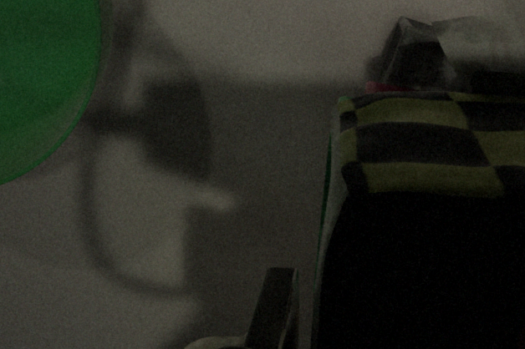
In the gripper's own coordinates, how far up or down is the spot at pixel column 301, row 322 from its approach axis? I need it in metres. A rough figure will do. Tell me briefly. It's 0.13 m down.
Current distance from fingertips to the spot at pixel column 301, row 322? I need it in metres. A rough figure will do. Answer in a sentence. The distance separating the spot at pixel column 301, row 322 from the fingertips is 0.24 m.
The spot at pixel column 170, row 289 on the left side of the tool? Yes
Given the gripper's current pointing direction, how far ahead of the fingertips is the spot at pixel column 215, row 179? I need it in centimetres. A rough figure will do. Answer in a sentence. To be level with the spot at pixel column 215, row 179, the gripper must still advance 20 cm.
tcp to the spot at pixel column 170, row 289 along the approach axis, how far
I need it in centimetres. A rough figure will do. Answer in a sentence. The axial distance from the jaws to the spot at pixel column 170, row 289 is 20 cm.
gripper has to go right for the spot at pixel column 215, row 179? No
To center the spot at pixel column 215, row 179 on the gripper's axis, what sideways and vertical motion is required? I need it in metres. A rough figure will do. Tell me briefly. You'd move 0.11 m to the left and 0.04 m down.
